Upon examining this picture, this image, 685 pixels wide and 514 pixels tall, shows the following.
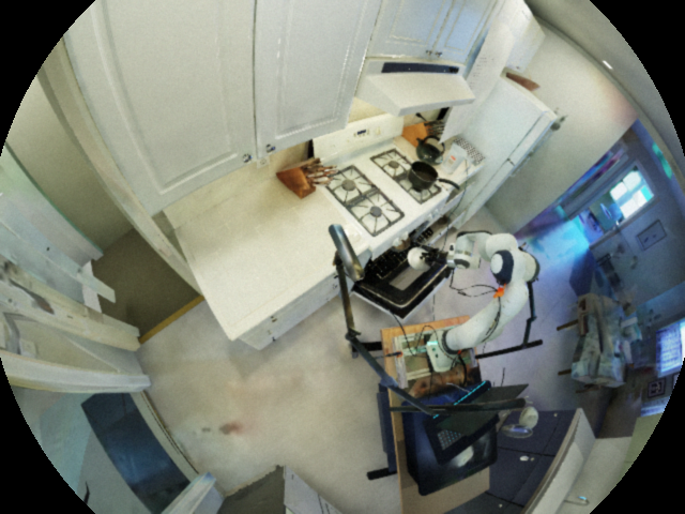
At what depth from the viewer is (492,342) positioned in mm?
2087

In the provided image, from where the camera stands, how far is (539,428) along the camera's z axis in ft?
3.904

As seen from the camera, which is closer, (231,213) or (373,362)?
(373,362)

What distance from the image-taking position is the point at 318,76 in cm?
57.2

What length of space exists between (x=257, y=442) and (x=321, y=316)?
1.140 meters

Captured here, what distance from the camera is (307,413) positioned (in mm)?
1551

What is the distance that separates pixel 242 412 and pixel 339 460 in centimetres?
82.0

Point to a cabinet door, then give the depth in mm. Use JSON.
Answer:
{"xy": [332, 44], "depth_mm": 492}

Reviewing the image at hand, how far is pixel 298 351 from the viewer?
175.1cm

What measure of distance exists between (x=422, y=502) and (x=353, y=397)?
3.178ft

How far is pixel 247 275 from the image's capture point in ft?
3.313

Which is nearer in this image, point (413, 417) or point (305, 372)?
point (413, 417)

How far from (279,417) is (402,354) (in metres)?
1.083

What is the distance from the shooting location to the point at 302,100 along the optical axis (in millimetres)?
616

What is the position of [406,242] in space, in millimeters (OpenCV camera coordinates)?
(434, -98, 1636)

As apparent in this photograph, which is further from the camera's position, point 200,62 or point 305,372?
point 305,372

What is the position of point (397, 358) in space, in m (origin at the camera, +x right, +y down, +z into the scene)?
(0.274, 0.504, 1.133)

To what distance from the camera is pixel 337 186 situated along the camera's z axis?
1.305m
